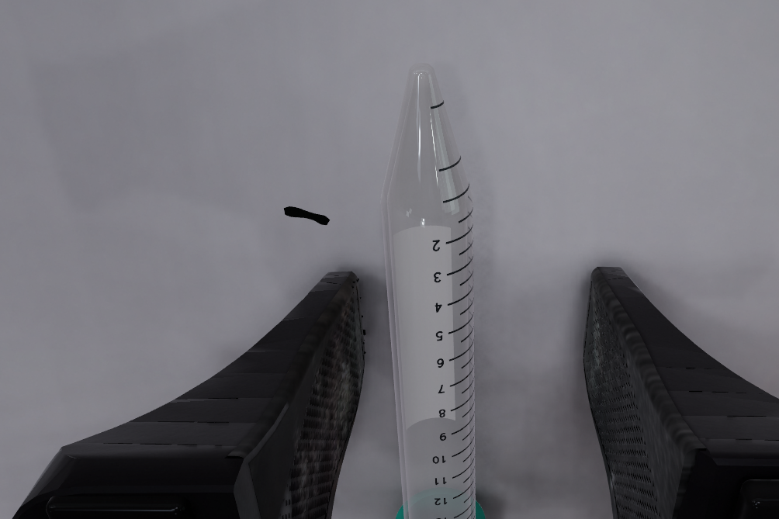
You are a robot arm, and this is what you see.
Is the spot at (386,488) to the gripper's left or to its right?
Answer:
Left, as far as I can tell.
sideways offset the spot at (25,491) vs gripper
Answer:
About 0.110 m to the left.
I need the approach-axis distance from the fingertips to the spot at (25,491).
Answer:
The spot at (25,491): 0.005 m.
Compute the depth of the spot at (386,488) in camera coordinates.
Answer:
Depth: 0.183 m.
